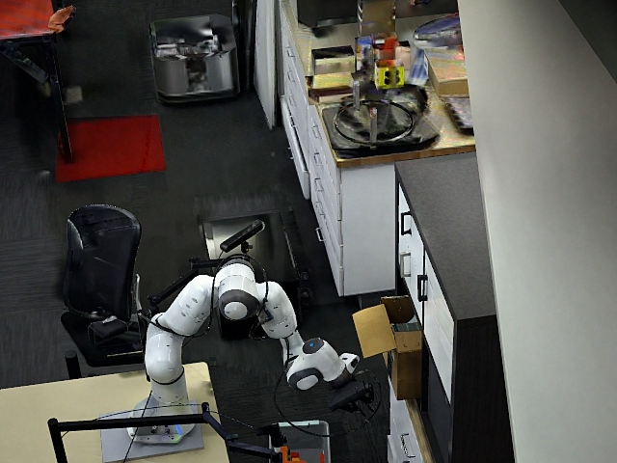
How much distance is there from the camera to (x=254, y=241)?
18.828 ft

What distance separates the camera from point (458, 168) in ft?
12.521

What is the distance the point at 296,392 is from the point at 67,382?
1.360 metres

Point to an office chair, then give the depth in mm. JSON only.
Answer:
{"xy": [92, 290], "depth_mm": 4812}

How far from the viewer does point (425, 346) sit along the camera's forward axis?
12.528 feet

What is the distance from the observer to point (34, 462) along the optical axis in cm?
394.7

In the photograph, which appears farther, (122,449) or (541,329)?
(122,449)

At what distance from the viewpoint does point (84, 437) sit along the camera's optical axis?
4.029m

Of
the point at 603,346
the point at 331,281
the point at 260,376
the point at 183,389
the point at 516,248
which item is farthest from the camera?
the point at 331,281

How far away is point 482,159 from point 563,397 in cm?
64.6

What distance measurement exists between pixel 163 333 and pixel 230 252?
6.210 feet

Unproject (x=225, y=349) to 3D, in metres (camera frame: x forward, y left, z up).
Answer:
(5.572, 0.377, -0.534)

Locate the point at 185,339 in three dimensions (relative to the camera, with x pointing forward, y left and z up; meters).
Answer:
(5.638, 0.563, -0.492)

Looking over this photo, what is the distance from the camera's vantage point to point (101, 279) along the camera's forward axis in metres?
4.802

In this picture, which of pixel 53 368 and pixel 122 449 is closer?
pixel 122 449

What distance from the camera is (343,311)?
5756mm

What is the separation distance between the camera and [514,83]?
2.486 metres

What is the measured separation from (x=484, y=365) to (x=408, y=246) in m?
0.597
